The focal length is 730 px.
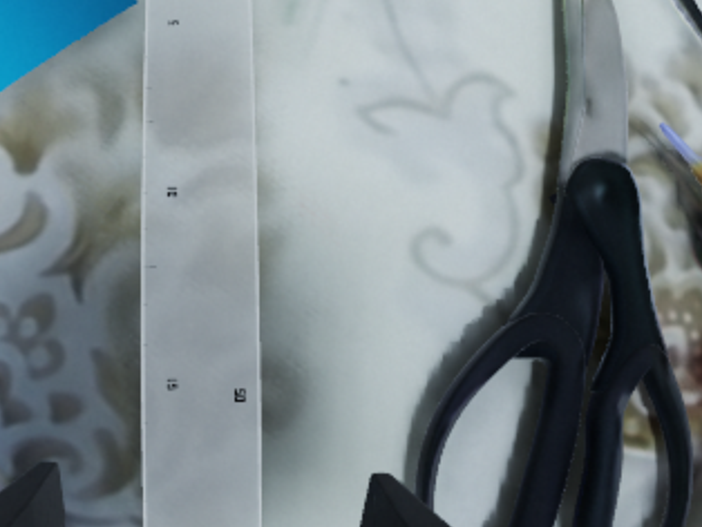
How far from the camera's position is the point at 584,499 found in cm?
18.8

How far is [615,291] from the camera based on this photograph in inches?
7.80

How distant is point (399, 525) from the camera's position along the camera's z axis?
0.092 m

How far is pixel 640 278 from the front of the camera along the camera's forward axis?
0.199 m

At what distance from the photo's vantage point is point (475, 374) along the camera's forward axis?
0.184m

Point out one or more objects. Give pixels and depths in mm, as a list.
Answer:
- black scissors (609, 204): 200 mm

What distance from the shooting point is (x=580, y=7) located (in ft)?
0.727

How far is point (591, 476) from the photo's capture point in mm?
188

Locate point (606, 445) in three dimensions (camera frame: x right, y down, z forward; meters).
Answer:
(0.071, 0.047, 0.187)

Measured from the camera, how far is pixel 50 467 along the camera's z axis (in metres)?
0.098
